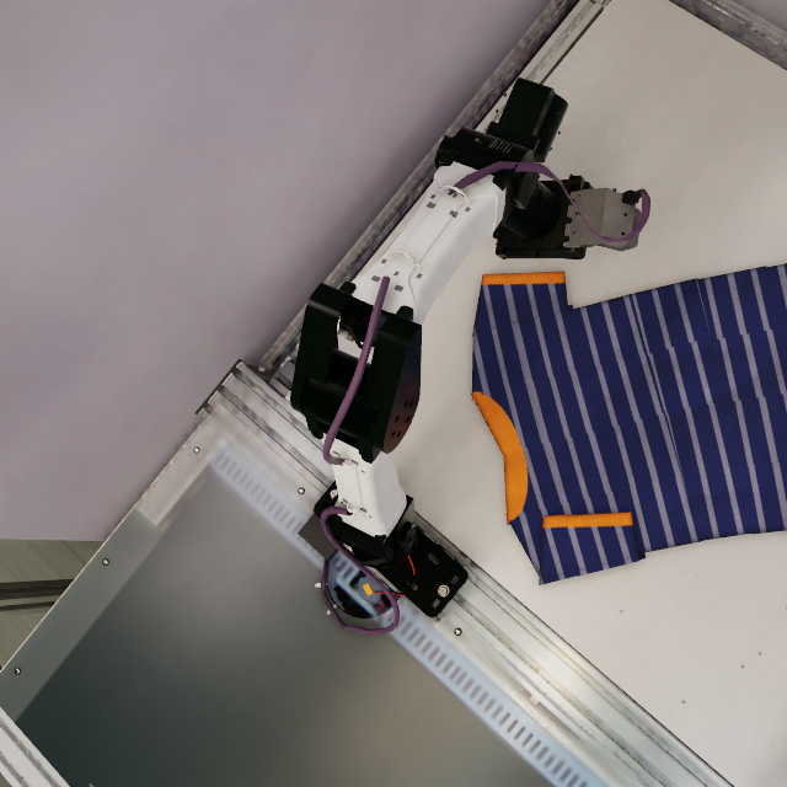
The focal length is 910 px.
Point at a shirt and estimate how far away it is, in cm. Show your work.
Pixel: (603, 432)
Opposite edges: (627, 295), (636, 561)
Span in pixels = √((636 − 627)² + (561 − 295)²) = 266 px
Physical span ≈ 31.4 cm
Depth = focal length × physical span ÷ span in pixels = 910 × 31.4 ÷ 266 = 107.4 cm
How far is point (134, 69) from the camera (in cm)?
73.3
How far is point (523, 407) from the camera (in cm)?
110.4
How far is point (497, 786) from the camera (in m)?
1.040
